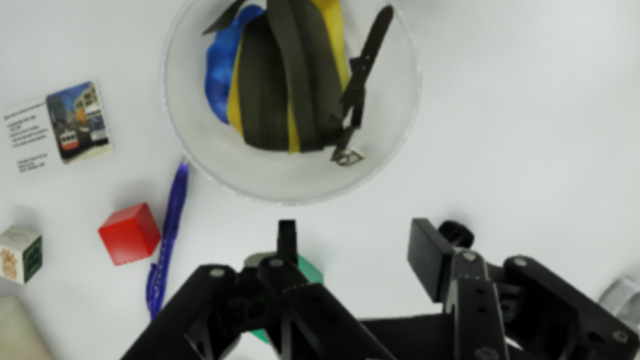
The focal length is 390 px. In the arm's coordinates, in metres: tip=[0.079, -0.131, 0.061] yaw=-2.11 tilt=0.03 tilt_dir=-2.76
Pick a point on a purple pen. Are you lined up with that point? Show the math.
Purple pen: pixel (164, 259)
Going straight down, the gripper lands at: (325, 175)
Offset right in the picture ~ -0.112 m
Offset up in the picture ~ -0.058 m
Picture right, in the arm's axes = (cos(yaw), sin(yaw)) = (cos(-2.11), sin(-2.11)) = (-0.513, -0.858)
Picture up, in the arm's axes = (-sin(yaw), cos(yaw)) = (0.858, -0.513)
Move = offset right * picture right + offset up * picture up = -0.112 * (-0.513, -0.858) + (-0.058) * (0.858, -0.513) = (0.008, 0.126) m
Goal = tip + move = (0.079, -0.131) + (0.008, 0.126) = (0.087, -0.005) m
Distance to move = sqrt(0.008**2 + 0.126**2) = 0.126 m
Lined up (within 0.02 m)? 0.126 >= 0.02, so no
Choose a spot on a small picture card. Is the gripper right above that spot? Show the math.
Small picture card: pixel (77, 125)
Going straight down, the gripper lands at: (325, 175)
Offset right in the picture ~ -0.169 m
Offset up in the picture ~ 0.039 m
Picture right, in the arm's axes = (cos(yaw), sin(yaw)) = (cos(-2.11), sin(-2.11)) = (-0.513, -0.858)
Picture up, in the arm's axes = (-sin(yaw), cos(yaw)) = (0.858, -0.513)
Move = offset right * picture right + offset up * picture up = -0.169 * (-0.513, -0.858) + 0.039 * (0.858, -0.513) = (0.120, 0.125) m
Goal = tip + move = (0.079, -0.131) + (0.120, 0.125) = (0.199, -0.006) m
Distance to move = sqrt(0.120**2 + 0.125**2) = 0.173 m
Lined up (within 0.02 m)? 0.173 >= 0.02, so no
